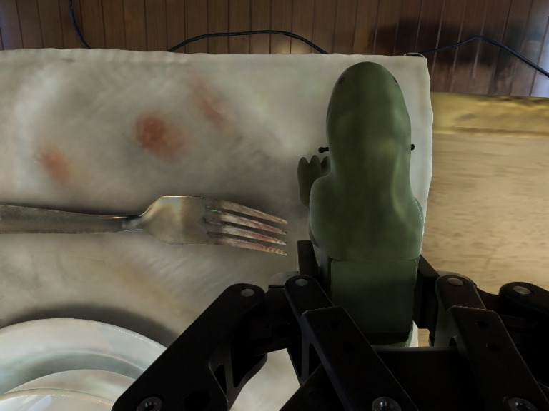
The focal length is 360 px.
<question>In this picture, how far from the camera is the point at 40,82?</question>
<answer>That's 16.5 centimeters.</answer>
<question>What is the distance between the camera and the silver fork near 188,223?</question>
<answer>Its depth is about 18.7 centimeters.</answer>
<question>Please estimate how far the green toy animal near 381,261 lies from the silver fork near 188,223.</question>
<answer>It comes to 10.2 centimeters.</answer>
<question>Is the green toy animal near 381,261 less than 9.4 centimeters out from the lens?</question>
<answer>no</answer>
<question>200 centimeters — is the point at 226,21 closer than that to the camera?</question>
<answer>yes</answer>
